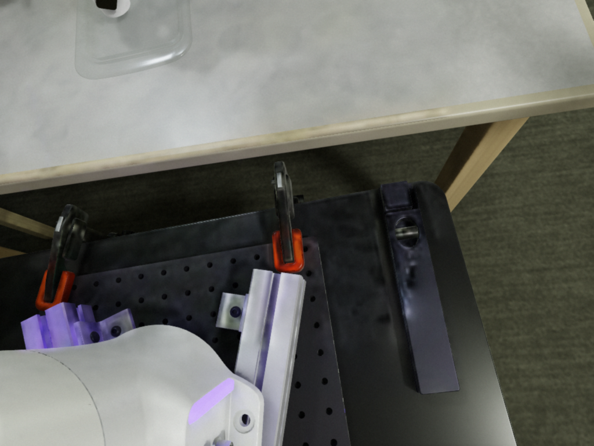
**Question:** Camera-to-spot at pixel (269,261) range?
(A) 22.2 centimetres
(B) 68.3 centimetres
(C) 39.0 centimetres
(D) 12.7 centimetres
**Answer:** (C) 39.0 centimetres

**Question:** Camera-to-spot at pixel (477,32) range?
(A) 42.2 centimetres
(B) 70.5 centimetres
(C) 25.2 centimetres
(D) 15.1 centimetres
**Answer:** (A) 42.2 centimetres

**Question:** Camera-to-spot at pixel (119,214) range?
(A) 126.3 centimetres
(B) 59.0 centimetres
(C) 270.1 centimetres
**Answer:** (A) 126.3 centimetres

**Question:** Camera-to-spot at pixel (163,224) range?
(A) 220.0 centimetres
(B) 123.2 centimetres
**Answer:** (B) 123.2 centimetres

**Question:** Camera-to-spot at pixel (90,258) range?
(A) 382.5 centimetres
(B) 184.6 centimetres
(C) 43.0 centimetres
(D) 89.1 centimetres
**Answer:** (C) 43.0 centimetres

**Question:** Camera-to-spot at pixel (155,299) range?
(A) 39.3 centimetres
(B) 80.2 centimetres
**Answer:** (A) 39.3 centimetres

